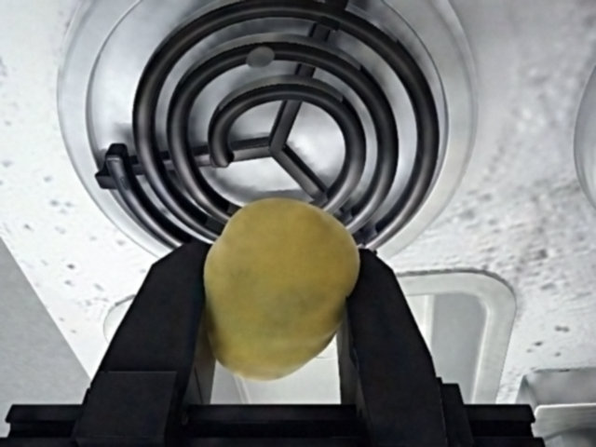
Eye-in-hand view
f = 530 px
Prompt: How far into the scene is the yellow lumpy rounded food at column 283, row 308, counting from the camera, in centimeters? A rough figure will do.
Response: 10 centimeters

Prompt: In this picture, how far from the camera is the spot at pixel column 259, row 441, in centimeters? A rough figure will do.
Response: 10 centimeters

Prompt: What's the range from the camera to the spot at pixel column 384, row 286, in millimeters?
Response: 114 millimeters

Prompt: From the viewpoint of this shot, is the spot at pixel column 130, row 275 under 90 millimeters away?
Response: No

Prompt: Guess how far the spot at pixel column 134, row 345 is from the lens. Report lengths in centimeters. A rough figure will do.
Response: 10 centimeters

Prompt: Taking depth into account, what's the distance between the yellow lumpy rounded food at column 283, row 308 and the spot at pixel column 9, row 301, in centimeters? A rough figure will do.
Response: 122 centimeters

